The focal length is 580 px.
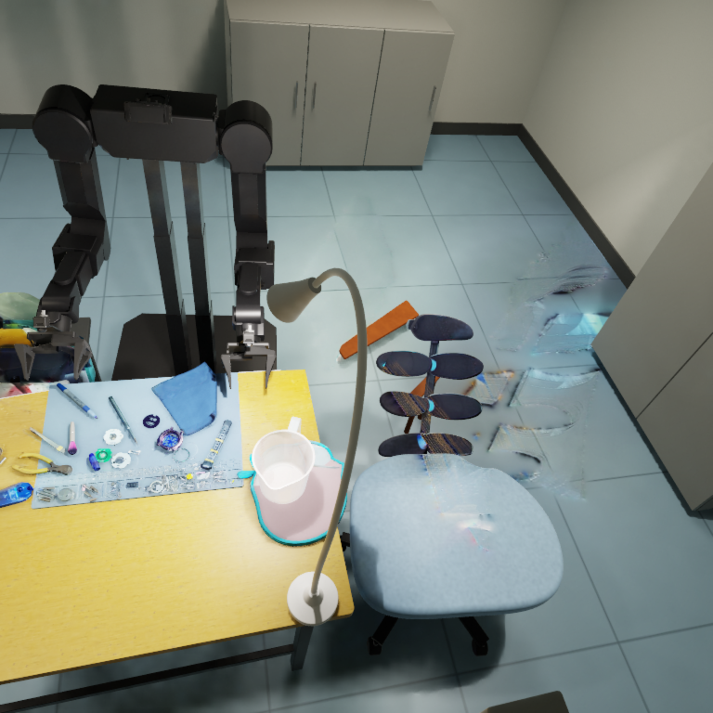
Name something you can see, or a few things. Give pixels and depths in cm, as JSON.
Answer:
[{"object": "translucent measuring jug", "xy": [274, 457], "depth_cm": 127.0}, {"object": "yellow handled cutting pliers", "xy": [55, 468], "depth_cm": 121.6}, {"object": "grey repair mat", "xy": [87, 428], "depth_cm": 129.8}, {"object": "blue cloth", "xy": [184, 393], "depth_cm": 138.8}]

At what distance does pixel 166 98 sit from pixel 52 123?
0.247 metres

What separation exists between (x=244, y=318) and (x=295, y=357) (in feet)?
4.142

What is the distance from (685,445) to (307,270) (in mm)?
1902

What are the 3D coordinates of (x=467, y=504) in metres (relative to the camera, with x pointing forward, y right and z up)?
(1.757, 0.337, -0.450)

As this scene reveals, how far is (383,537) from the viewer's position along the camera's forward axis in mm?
1655

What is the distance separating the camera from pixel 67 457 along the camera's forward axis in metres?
1.247

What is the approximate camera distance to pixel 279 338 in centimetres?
268.7

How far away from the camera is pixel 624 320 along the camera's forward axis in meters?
2.626

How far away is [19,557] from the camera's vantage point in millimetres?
1105

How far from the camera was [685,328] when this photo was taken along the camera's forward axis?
228.9 centimetres

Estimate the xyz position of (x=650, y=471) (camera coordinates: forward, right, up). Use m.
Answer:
(2.485, 1.264, -0.493)

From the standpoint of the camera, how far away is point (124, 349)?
2.229 metres

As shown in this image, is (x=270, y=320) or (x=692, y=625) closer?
(x=692, y=625)

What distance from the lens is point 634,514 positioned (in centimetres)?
233.6

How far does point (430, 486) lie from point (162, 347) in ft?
3.870

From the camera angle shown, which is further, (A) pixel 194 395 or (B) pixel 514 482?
(B) pixel 514 482

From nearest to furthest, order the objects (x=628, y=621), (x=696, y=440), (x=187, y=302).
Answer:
(x=628, y=621) < (x=696, y=440) < (x=187, y=302)
